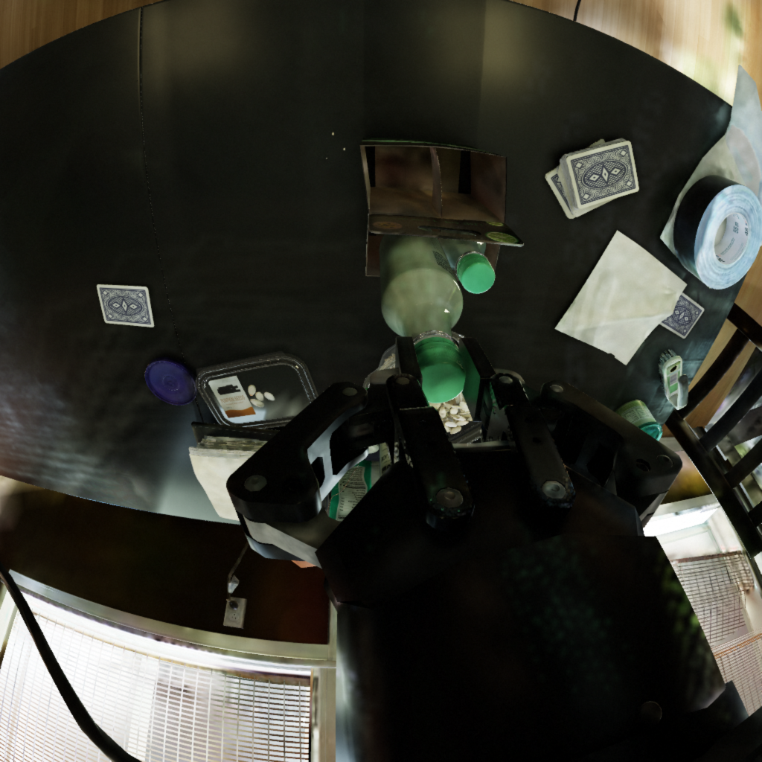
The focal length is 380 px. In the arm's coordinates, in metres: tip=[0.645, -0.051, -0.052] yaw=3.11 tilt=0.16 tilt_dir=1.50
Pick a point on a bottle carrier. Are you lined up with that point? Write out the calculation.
Bottle carrier: pixel (404, 184)
Going straight down, the gripper lands at: (432, 347)
Error right in the image ≈ 0.005 m, after correcting for the viewing angle (in raw pixels, the point is left of the landing spot)
Error up in the image ≈ 0.029 m
Image right, in the arm's axes = (cos(yaw), sin(yaw)) = (cos(3.11), sin(3.11)) = (-1.000, 0.032)
Image up, in the arm's axes = (-sin(yaw), cos(yaw)) = (-0.032, -1.000)
Move = error right × image right + error up × image up = 0.005 × (-1.000, 0.032) + 0.029 × (-0.032, -1.000) = (-0.006, -0.029) m
Goal = tip + move = (0.645, -0.051) + (-0.006, -0.029) = (0.639, -0.080) m
Length of the move = √((-0.006)² + (-0.029)²) = 0.030 m
Lined up (within 0.02 m)? 0.030 ≥ 0.02, so no
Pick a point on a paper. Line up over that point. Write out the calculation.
Paper: pixel (612, 307)
Going straight down, the gripper lands at: (432, 347)
Error right in the image ≈ 0.300 m
Error up in the image ≈ -0.106 m, after correcting for the viewing angle (in raw pixels, the point is above the landing spot)
Image right, in the arm's axes = (cos(yaw), sin(yaw)) = (cos(3.11), sin(3.11)) = (-1.000, 0.032)
Image up, in the arm's axes = (-sin(yaw), cos(yaw)) = (-0.032, -1.000)
Move = error right × image right + error up × image up = 0.300 × (-1.000, 0.032) + (-0.106) × (-0.032, -1.000) = (-0.297, 0.116) m
Goal = tip + move = (0.645, -0.051) + (-0.297, 0.116) = (0.348, 0.065) m
Length of the move = √((-0.297)² + 0.116²) = 0.319 m
Lined up before the move (within 0.02 m)? 0.319 ≥ 0.02, so no
